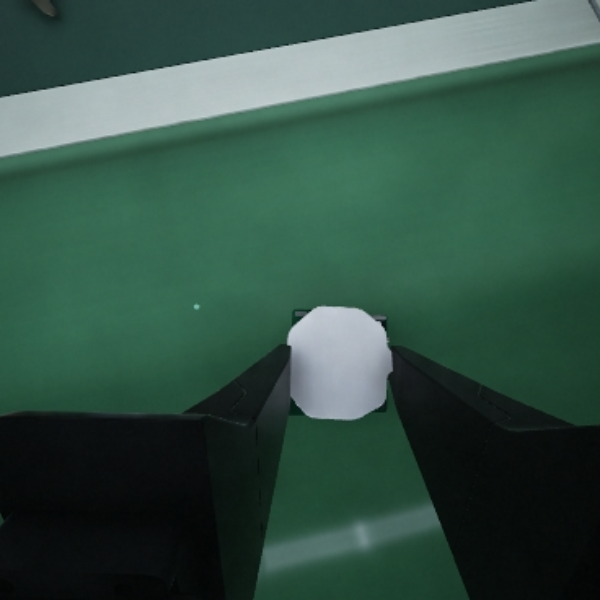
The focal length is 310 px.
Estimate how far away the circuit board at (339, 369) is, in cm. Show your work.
Actual span ≈ 3.7 cm
Edge pixels: (339, 306), (339, 419)
Span in pixels = 419 - 306 = 113 px
Distance from the camera = focal length × actual span / span in pixels = 310 × 3.7 / 113 = 10.2 cm
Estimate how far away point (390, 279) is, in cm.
16.5
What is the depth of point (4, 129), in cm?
18.0
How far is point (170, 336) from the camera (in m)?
0.158
